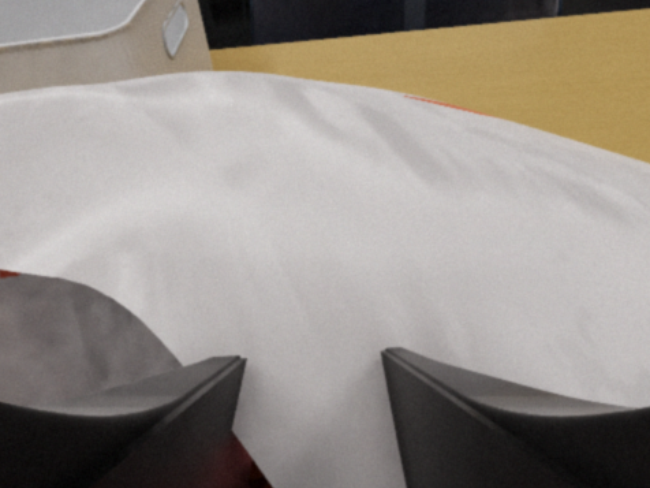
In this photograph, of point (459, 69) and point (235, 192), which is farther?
point (459, 69)

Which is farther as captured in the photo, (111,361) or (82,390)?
(111,361)

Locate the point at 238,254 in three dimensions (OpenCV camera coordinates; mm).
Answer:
(-19, 2, 96)

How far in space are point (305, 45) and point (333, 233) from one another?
64.8 cm

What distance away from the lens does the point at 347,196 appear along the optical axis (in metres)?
0.11

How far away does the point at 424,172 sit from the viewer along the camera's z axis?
0.12 meters

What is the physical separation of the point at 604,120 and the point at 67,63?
1.728 ft

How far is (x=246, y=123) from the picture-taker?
12.3 cm

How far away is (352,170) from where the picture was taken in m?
0.12

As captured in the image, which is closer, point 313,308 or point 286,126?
point 313,308

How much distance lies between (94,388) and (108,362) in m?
0.02

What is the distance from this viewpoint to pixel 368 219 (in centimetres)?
10.9

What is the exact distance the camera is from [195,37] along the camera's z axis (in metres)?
0.56

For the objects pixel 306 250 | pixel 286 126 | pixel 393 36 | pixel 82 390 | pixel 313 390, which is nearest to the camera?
pixel 313 390

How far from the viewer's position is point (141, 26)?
392 mm

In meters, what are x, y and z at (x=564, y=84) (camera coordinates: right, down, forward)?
(0.283, -0.190, 0.530)

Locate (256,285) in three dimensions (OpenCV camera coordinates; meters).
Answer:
(-0.014, 0.008, 0.090)

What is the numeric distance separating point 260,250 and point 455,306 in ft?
0.14

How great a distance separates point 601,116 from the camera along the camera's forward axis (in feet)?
1.57

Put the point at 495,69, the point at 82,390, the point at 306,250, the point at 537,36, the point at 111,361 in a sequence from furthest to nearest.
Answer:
the point at 537,36, the point at 495,69, the point at 111,361, the point at 82,390, the point at 306,250

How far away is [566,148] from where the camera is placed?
151mm

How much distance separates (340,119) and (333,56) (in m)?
0.56

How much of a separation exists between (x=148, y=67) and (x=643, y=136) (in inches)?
19.24
